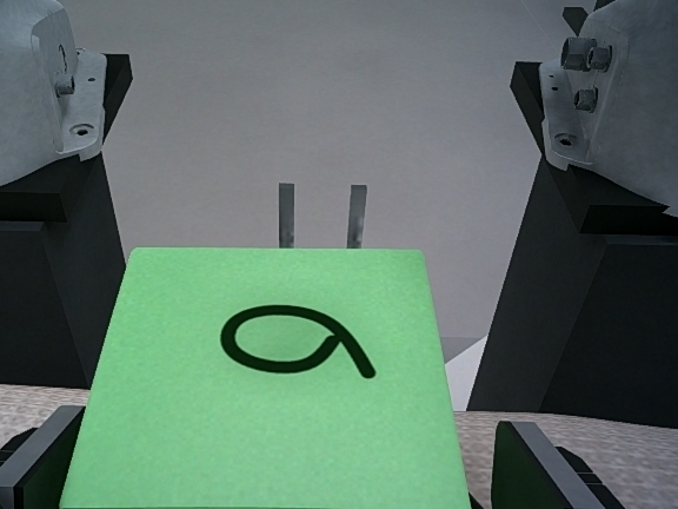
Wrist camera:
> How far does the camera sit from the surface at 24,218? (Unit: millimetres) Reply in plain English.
The depth of the surface at 24,218 is 414 mm.
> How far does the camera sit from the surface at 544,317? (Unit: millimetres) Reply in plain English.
The depth of the surface at 544,317 is 535 mm.
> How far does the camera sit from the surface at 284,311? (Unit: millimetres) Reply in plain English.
The depth of the surface at 284,311 is 143 mm.
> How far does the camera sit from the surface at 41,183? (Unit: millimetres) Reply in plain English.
The depth of the surface at 41,183 is 409 mm.
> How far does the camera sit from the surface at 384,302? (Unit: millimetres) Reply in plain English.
The depth of the surface at 384,302 is 147 mm.
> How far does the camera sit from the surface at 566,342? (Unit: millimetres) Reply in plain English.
The depth of the surface at 566,342 is 489 mm.
